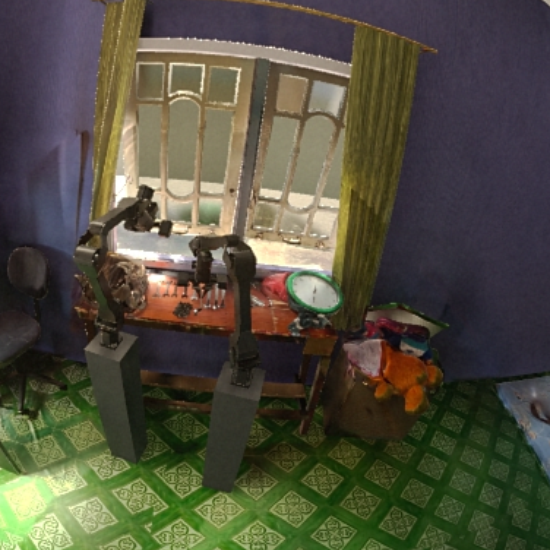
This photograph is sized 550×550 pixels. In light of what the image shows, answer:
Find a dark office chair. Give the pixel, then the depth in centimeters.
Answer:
(21,329), 128.6 centimeters

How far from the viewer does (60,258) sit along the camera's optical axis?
1.412 metres

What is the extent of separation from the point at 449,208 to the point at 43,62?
2078 millimetres

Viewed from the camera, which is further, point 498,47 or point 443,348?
point 443,348

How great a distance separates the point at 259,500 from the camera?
1258 millimetres

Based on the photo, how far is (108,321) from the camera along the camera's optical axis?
37.64 inches

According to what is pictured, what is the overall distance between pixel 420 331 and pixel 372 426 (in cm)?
57.1

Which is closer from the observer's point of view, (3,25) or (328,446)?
(3,25)

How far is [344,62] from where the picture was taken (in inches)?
46.07

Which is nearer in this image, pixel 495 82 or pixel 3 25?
pixel 3 25

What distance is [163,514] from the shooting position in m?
1.088

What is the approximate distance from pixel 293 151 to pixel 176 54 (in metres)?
0.667

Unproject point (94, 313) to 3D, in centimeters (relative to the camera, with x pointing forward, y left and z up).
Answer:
(113.0, 69.3, -15.2)

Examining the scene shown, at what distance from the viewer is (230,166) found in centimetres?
144.0

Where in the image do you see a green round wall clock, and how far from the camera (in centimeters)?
(302, 284), 150.9 centimeters

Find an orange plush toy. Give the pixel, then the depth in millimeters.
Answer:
(411,369), 1420 millimeters

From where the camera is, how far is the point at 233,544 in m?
1.038

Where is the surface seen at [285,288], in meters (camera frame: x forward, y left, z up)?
(1.454, -0.049, -0.061)

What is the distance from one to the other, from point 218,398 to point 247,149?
937 millimetres

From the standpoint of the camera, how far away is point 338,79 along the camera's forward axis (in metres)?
1.205
